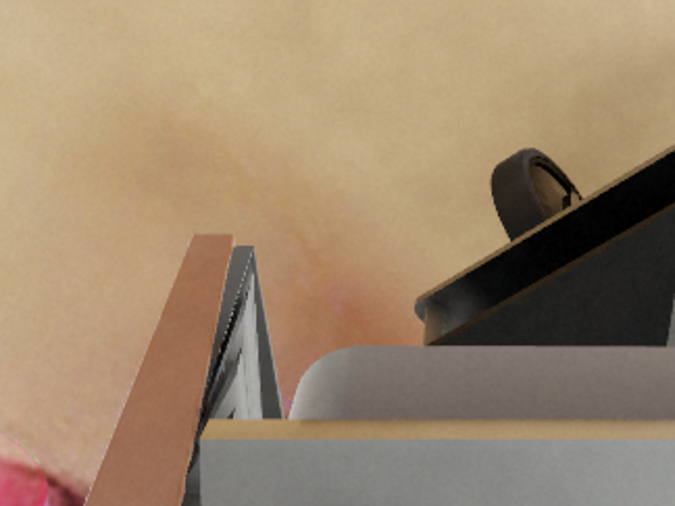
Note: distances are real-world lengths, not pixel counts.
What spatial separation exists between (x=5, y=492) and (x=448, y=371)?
5.998 feet

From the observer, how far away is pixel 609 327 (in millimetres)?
1127

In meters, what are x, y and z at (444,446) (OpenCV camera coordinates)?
(0.004, 0.006, 0.040)

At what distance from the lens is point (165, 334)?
0.11 m

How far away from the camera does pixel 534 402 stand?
49 millimetres

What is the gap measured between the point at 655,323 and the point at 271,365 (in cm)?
103.2

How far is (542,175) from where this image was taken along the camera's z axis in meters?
1.41

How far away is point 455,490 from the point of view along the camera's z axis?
0.04m

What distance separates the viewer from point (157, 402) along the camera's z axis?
10.5 centimetres

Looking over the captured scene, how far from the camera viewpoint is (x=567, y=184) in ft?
4.76

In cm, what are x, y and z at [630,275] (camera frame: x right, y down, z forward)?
(26.3, 2.1, 109.1)

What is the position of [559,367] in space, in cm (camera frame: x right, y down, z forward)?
(1.0, 0.5, 5.4)

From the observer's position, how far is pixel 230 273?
121 millimetres

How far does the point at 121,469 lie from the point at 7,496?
1777 millimetres

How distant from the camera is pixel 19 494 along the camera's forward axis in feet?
5.94
